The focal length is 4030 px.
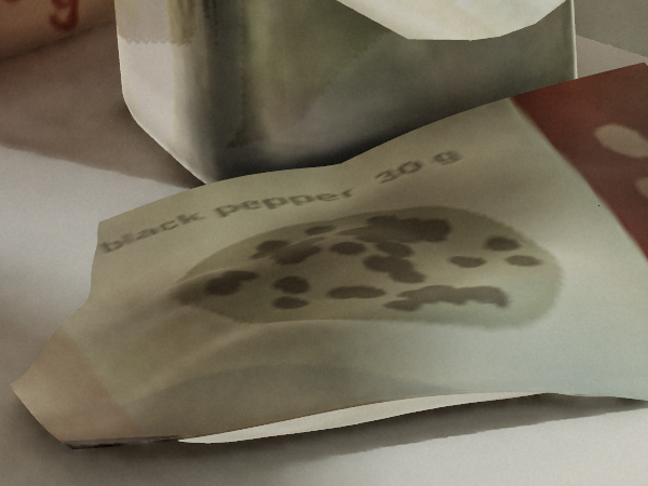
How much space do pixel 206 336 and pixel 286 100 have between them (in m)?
0.066

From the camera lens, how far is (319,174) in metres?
0.468

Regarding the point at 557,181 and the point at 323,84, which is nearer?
the point at 557,181

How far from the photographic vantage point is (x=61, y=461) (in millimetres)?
411

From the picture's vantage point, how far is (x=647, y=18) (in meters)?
0.516

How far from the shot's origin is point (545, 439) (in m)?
0.406

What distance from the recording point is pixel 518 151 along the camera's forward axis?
0.452 metres

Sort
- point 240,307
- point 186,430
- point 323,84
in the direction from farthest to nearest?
point 323,84
point 240,307
point 186,430

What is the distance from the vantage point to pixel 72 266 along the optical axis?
0.463 m

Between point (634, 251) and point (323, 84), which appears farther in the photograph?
point (323, 84)

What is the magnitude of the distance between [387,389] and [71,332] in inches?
2.15

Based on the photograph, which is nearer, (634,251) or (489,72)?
(634,251)

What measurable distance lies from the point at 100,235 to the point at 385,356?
0.253ft

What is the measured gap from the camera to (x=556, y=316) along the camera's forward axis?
41.2 cm

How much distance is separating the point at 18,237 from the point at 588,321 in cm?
8.7

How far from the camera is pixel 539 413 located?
1.353 ft

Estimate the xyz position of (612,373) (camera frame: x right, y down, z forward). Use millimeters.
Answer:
(29, 13, 411)

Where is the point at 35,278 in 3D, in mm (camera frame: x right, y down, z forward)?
(-33, 4, 461)

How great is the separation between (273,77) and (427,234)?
46mm

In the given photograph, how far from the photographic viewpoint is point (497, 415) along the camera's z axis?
413 mm

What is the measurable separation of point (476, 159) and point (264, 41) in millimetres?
34

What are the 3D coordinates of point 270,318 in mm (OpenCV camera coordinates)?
(-6, 8, 417)

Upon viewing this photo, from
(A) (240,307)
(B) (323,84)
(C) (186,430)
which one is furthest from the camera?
(B) (323,84)
